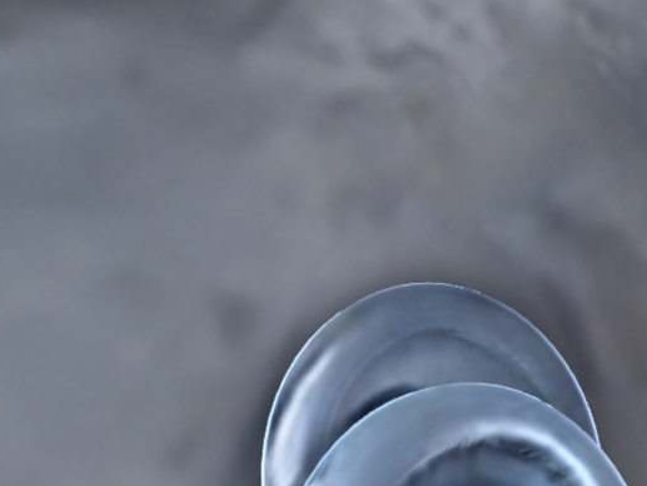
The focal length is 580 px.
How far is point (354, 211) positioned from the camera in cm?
15.0

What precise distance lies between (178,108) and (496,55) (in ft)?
0.336

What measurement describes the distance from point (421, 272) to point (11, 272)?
0.306 ft

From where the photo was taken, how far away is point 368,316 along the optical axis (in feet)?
0.420

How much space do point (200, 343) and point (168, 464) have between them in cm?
2.5

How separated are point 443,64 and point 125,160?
0.320 ft

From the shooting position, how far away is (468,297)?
0.139 meters

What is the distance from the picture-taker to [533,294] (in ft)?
0.527

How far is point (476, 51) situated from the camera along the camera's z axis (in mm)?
184

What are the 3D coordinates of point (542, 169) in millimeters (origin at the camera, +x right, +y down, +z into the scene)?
(67, -22, 178)

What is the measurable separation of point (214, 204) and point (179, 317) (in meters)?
0.028

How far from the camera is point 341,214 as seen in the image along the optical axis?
0.148 m

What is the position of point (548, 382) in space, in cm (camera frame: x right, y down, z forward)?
(5.6, 3.5, 13.9)

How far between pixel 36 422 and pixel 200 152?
0.068 meters

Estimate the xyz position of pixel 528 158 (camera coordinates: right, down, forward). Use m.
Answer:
(0.063, -0.025, 0.177)

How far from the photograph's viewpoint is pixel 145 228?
0.426ft

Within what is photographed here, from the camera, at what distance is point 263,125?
0.149 metres

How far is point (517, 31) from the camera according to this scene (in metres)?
0.194
